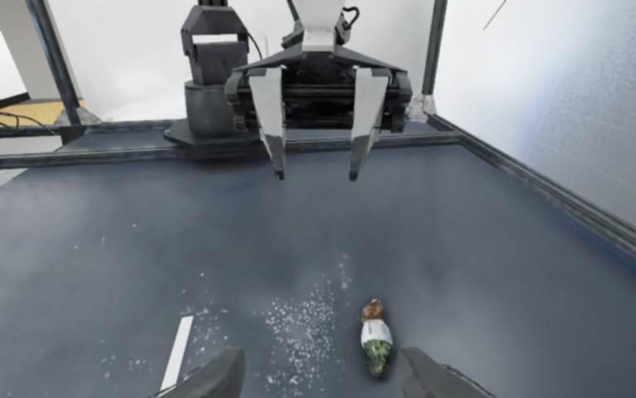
1. is the candy at (372,348) further away than 90 mm from cam
Yes or no?
yes
2. quick q: pixel (269,62) under 700 mm from the cam? Yes or no?
yes
3. Could you work out the distance between pixel (18,221) and the candy at (372,348) (mm)? Reply in plain English.
About 433 mm, straight-line.
